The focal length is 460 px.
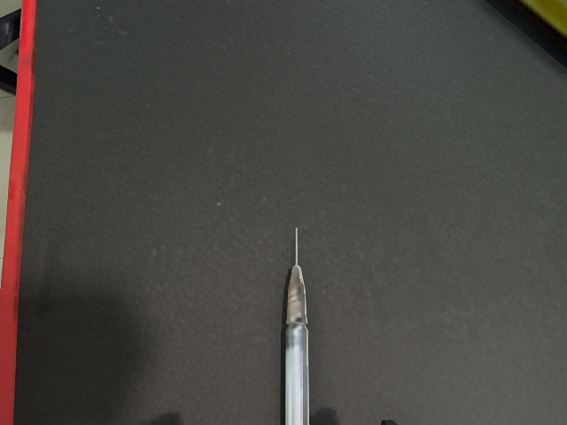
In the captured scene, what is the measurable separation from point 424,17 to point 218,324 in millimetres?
138

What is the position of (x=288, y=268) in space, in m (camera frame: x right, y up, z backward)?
(0.002, -0.018, -0.147)

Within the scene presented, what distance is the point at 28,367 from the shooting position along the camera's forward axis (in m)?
0.141

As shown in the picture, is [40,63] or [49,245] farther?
[40,63]

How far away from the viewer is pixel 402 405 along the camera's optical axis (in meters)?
0.132

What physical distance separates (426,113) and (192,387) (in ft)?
0.393

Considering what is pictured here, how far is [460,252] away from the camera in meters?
0.146

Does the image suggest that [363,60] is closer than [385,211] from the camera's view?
No

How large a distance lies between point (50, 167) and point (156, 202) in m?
0.042

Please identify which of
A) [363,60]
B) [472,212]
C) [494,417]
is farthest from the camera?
[363,60]

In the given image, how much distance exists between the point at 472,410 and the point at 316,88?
117 millimetres

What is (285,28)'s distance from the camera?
180 mm

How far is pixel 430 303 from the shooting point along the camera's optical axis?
141 millimetres

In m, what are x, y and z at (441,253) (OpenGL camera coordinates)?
(0.050, -0.013, -0.146)

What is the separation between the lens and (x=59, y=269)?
0.496 ft

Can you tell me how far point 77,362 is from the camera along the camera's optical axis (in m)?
0.141

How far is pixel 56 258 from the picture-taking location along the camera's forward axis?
0.152 meters
